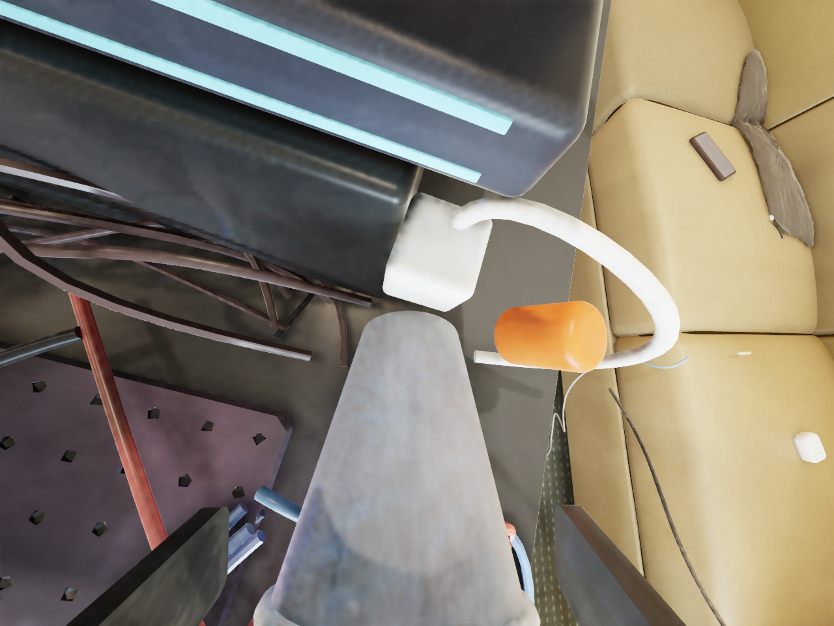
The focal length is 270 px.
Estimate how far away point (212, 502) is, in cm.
13.0
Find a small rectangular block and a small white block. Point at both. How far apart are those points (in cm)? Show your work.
Small rectangular block: at (700, 145), depth ≈ 62.8 cm
Small white block: at (812, 442), depth ≈ 52.5 cm
Difference across the image ≈ 65.1 cm
Depth difference = 62.8 - 52.5 = 10.3 cm
Distance = sqrt(difference across the image^2 + depth difference^2) = sqrt(65.1^2 + 10.3^2) = 65.9 cm
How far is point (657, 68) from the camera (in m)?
0.68
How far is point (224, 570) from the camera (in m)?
0.07
